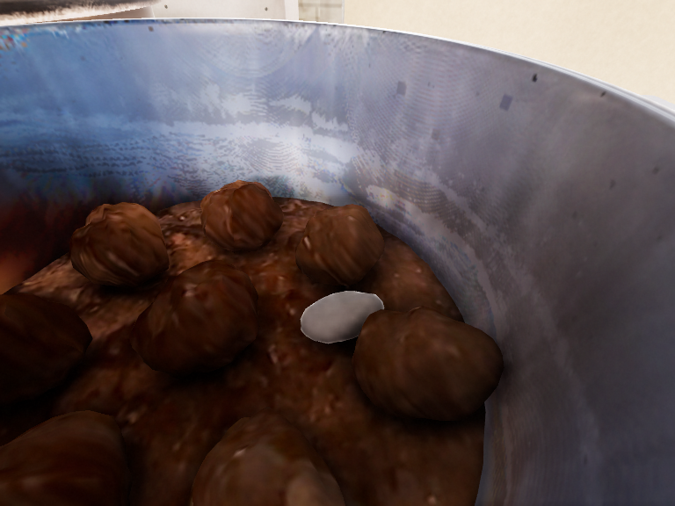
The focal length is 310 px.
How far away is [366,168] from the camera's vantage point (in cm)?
12.1

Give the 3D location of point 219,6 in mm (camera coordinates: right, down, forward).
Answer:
(-160, -332, 417)

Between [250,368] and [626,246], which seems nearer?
[626,246]

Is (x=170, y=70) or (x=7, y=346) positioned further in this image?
(x=170, y=70)

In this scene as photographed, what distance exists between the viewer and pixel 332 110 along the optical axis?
11.5 centimetres

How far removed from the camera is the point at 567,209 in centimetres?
6.0

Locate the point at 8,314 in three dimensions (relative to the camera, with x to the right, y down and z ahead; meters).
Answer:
(-0.072, 0.013, 0.067)

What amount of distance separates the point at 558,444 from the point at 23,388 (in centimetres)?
10.6

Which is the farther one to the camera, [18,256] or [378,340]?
[18,256]

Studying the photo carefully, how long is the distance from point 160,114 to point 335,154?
0.220ft

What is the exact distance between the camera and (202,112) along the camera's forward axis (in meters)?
0.12

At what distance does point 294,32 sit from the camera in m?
0.10

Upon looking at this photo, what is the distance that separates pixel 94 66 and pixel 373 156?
96mm

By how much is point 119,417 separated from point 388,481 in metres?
0.06

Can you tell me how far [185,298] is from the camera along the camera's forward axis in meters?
0.07

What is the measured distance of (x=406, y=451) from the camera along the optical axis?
0.07 metres

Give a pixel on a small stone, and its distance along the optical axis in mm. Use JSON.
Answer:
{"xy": [339, 320], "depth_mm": 84}

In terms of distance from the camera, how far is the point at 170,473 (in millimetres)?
65
